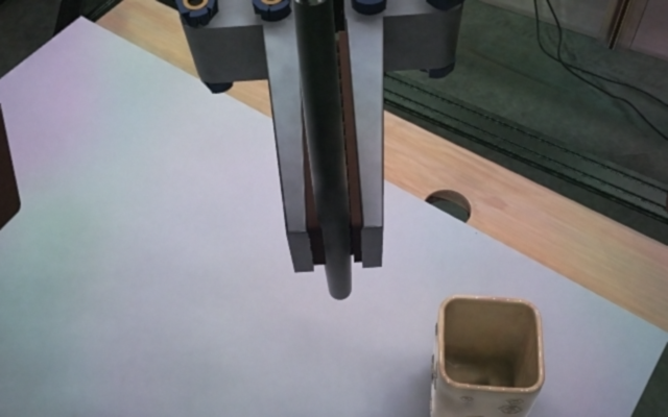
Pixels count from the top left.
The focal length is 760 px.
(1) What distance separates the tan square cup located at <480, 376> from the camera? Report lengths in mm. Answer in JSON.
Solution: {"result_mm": 685}
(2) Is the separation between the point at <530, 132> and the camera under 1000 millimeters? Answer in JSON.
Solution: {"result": false}
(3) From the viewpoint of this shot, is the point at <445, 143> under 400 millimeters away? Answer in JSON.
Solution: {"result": false}
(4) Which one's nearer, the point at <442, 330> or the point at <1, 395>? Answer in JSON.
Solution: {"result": "point at <442, 330>"}
